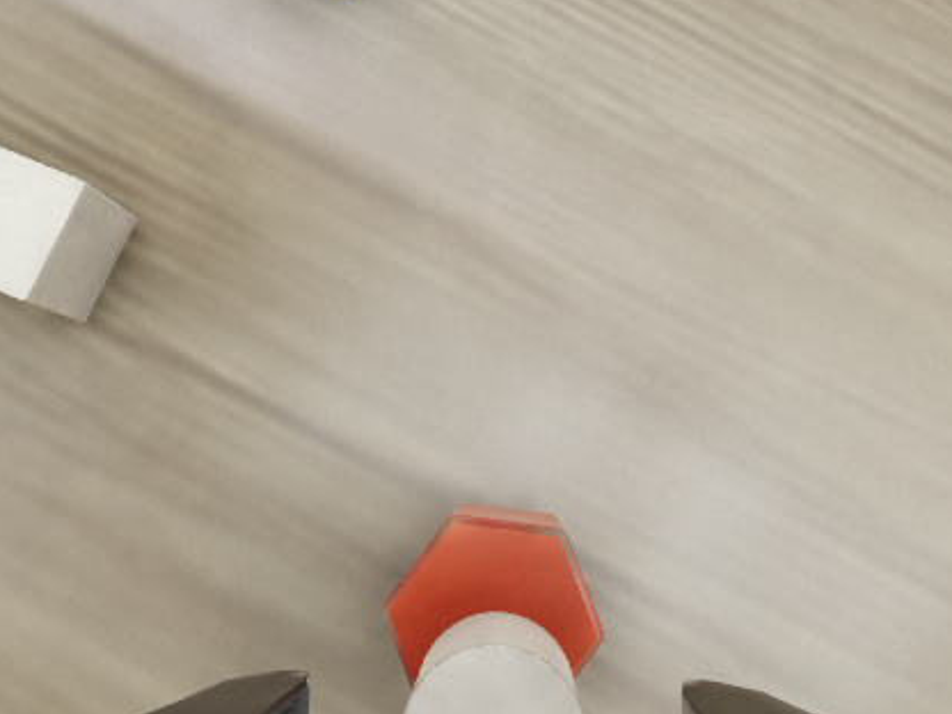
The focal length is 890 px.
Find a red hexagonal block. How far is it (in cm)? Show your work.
Location: (538, 557)
Edge pixels: (387, 598), (587, 587)
Size in the image = √((587 - 387)² + (598 - 587)²) = 200 px
Real size ≈ 3.8 cm
Depth = focal length · real size / size in the image = 890 · 3.8 / 200 = 16.9 cm
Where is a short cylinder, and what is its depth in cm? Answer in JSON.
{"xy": [516, 683], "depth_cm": 13.6}
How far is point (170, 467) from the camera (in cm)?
20.8
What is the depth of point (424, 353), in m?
0.212
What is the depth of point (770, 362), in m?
0.212
